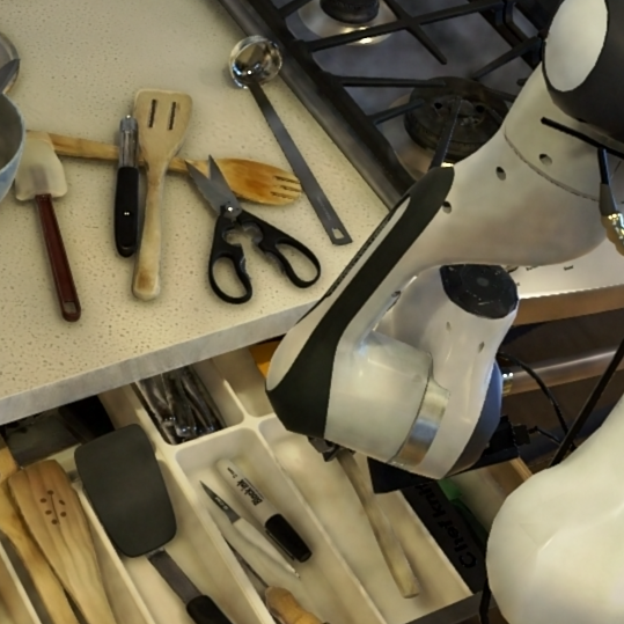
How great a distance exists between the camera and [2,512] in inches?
60.38

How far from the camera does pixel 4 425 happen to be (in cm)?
164.3

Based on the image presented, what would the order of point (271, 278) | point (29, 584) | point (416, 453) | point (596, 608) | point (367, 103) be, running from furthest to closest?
point (367, 103), point (271, 278), point (29, 584), point (416, 453), point (596, 608)

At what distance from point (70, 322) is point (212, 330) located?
0.134 m

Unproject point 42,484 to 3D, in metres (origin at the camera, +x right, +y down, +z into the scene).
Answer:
(-0.250, 0.160, 1.557)

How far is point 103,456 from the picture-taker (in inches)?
62.26

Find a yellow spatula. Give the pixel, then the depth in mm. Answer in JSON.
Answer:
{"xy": [390, 544], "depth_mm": 1569}

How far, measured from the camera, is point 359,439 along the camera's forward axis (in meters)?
1.324

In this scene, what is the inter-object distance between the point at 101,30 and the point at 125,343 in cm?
46.9

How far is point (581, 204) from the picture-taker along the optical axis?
3.876ft

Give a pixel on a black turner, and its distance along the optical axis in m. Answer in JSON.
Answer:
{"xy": [117, 459], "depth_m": 1.587}

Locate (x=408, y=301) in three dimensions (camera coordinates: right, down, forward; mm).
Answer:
(78, -9, 1373)

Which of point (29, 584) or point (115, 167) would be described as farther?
point (115, 167)

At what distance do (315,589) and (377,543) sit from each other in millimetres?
75

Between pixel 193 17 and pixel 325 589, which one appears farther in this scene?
pixel 193 17

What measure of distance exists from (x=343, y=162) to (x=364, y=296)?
534mm

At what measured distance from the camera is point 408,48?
1.986m

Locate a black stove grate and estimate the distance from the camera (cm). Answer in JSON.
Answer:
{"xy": [280, 29], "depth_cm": 185.7}

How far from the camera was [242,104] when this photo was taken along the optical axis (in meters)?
1.821

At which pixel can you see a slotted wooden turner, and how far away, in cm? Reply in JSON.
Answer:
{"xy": [154, 145], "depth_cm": 172.6}

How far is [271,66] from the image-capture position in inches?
72.76
